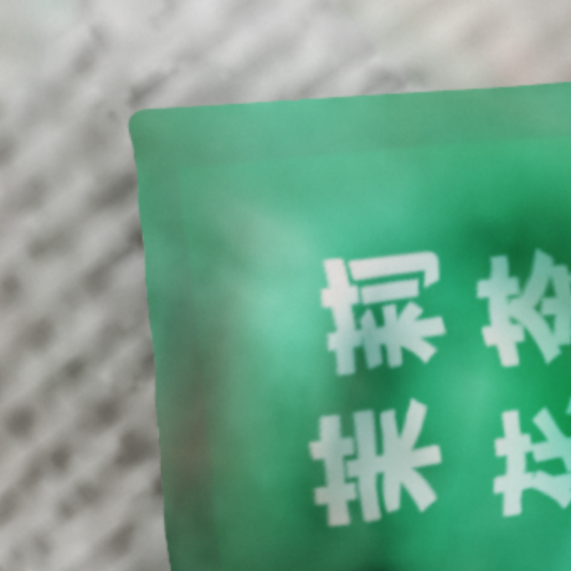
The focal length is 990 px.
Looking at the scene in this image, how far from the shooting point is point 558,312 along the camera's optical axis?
12.3 centimetres

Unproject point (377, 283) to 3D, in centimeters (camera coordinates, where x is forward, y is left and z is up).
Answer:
(11.6, -1.1, 0.0)

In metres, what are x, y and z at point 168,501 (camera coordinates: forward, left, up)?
(0.111, 0.013, -0.025)

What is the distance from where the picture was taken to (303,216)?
4.48 inches

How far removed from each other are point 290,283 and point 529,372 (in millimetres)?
32

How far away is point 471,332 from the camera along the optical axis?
12.1 centimetres

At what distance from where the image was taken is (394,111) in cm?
11.8

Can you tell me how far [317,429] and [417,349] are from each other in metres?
0.01

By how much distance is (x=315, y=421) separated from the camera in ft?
0.37

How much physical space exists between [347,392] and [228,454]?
1.6 cm

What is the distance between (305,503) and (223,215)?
35mm

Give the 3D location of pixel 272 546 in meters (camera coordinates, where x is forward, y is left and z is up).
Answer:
(0.114, 0.002, -0.031)

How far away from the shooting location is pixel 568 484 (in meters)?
0.12

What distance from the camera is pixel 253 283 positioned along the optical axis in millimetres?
113

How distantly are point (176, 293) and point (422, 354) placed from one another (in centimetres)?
3.0

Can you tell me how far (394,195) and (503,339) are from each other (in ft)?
0.07

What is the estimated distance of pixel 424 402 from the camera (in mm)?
118

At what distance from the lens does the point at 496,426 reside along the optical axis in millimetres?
121
